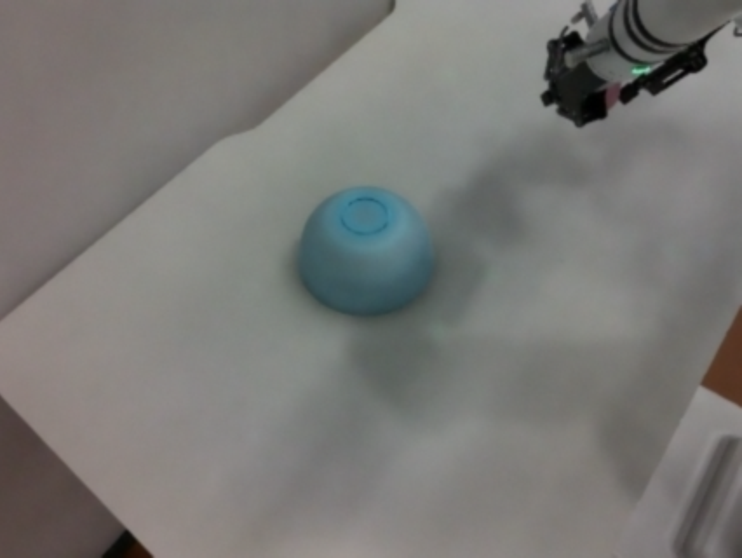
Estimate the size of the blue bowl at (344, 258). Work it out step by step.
Actual size ≈ 14.1 cm
Edges: (298, 251), (433, 251)
Apparent size = 433 − 298 = 135 px
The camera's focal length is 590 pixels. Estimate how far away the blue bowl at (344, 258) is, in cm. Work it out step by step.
Depth = focal length × actual size ÷ apparent size = 590 × 14.1 ÷ 135 = 61.6 cm
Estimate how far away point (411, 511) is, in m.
0.50
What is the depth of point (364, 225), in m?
0.58
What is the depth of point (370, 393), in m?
0.56
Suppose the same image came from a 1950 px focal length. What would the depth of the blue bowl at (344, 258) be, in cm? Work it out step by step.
Depth = focal length × actual size ÷ apparent size = 1950 × 14.1 ÷ 135 = 203.7 cm
